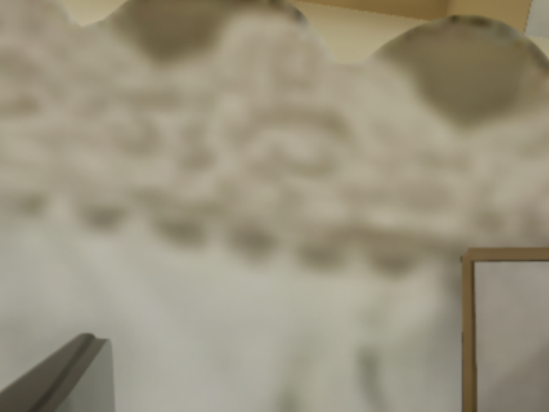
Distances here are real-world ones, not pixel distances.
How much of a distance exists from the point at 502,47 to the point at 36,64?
0.039 m

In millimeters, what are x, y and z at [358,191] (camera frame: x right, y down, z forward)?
(7, -1, 106)

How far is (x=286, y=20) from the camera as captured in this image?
0.325 feet

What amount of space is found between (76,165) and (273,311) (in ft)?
0.073

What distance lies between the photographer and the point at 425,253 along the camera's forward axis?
108mm

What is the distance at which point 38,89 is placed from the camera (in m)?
0.104

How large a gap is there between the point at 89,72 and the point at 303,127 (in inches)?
0.73

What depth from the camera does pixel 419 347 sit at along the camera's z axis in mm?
112

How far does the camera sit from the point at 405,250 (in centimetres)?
10.8

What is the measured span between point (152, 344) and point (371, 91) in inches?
1.27

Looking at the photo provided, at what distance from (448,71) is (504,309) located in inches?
0.82

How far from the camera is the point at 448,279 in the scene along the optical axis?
0.359 ft

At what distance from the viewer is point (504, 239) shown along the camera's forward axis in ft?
0.352

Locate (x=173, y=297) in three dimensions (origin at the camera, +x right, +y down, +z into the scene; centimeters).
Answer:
(-0.9, 0.8, 11.2)

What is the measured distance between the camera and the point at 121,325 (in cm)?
11.3

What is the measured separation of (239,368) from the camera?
0.114 m

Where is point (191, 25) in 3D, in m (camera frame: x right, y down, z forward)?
(-0.007, -0.015, 0.100)
